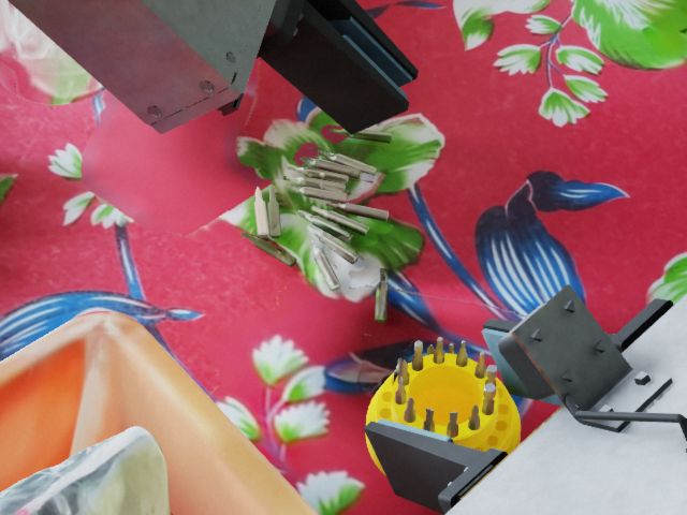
> Along the viewing direction, how far away is point x=67, y=387, in centimetres? Just the number.
73.7
> Along the viewing direction, how far away is point x=19, y=504, in centimetres? Just the number.
67.7
> Along the viewing direction, how far away is point x=480, y=402, in centimetres? Just the number.
77.4
